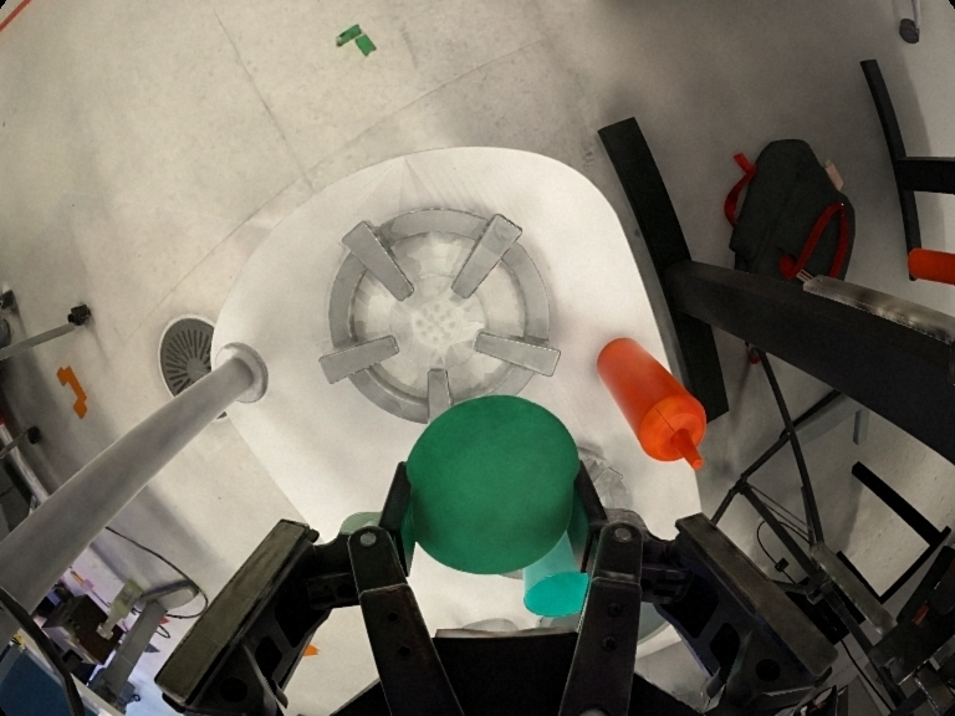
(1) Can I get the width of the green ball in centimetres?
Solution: roughly 5.4 cm
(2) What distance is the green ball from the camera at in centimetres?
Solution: roughly 11.6 cm
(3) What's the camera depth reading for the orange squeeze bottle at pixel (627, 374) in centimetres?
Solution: roughly 20.7 cm
